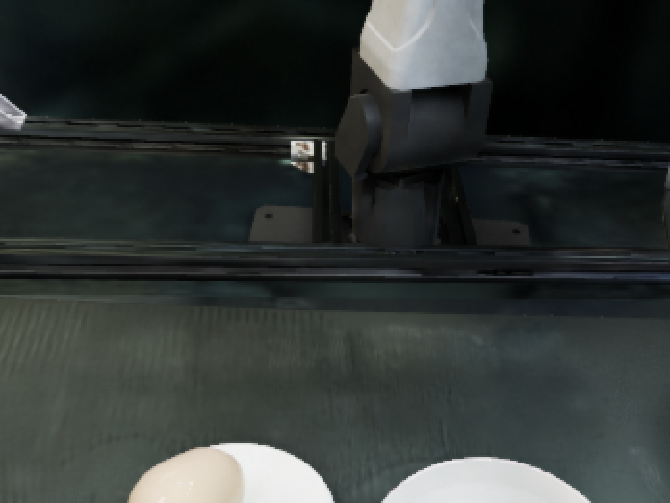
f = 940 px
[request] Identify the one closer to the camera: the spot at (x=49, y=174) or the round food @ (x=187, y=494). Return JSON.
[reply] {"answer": "round food @ (x=187, y=494)"}
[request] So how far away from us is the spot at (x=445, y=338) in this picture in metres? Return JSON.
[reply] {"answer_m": 0.590}
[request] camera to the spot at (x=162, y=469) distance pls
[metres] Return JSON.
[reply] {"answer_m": 0.436}
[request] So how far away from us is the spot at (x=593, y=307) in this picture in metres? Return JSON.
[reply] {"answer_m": 0.622}
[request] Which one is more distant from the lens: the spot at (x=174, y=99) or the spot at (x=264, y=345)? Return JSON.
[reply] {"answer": "spot at (x=174, y=99)"}
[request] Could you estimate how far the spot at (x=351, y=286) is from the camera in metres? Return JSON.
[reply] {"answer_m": 0.637}
